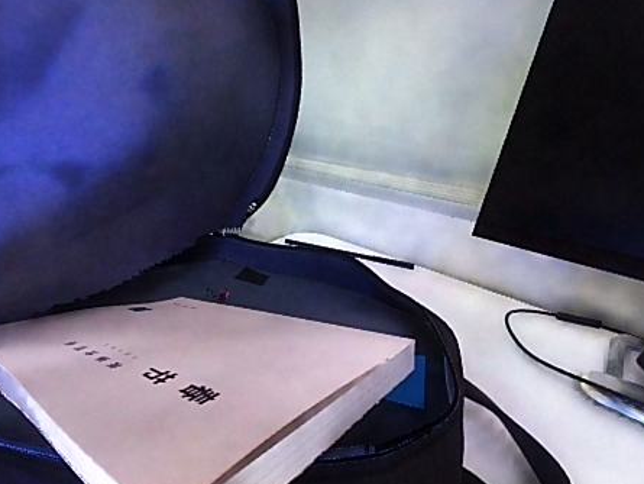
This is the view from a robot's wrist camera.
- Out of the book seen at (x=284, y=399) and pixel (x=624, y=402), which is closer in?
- Weighing the book seen at (x=284, y=399) against pixel (x=624, y=402) for camera distance, the nearer is the book seen at (x=284, y=399).
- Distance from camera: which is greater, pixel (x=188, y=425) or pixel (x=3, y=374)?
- Between pixel (x=188, y=425) and pixel (x=3, y=374), the more distant from the lens is pixel (x=3, y=374).
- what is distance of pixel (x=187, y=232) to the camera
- Looking through the camera, pixel (x=187, y=232) is about 32.1 centimetres away.
